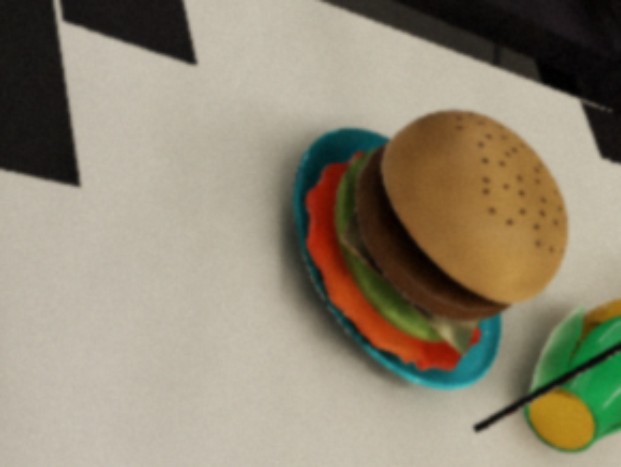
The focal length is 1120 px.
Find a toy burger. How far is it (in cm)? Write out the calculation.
Pixel: (500, 240)
Opposite edges: (341, 310), (529, 145)
Size in the image = sqrt((529 - 341)^2 + (310 - 145)^2) = 250 px
True size: about 7.7 cm
Distance = focal length * true size / size in the image = 1120 * 7.7 / 250 = 34.5 cm
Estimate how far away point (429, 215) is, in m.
0.33
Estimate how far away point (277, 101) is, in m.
0.39
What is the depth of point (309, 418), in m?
0.34
